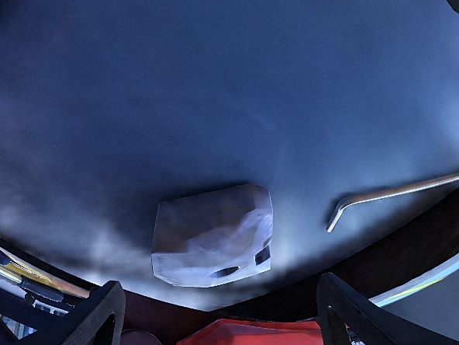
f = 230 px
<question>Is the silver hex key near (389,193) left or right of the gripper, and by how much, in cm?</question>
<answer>Best guess: 8.4cm right.</answer>
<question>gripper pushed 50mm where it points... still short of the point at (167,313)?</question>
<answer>Nope.</answer>
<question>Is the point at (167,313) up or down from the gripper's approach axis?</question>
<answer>It's down in the gripper's frame.</answer>
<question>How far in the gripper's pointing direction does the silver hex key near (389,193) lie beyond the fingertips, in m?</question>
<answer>Approx. 0.016m.</answer>
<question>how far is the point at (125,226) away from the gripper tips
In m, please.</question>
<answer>approx 0.061m</answer>
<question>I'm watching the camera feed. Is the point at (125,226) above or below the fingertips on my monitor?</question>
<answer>In the photo, the point at (125,226) is above the fingertips.</answer>
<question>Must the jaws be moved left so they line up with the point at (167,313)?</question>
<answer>Yep.</answer>
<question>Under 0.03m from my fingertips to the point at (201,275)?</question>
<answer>Yep.</answer>
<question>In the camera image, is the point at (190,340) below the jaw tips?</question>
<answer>Yep.</answer>
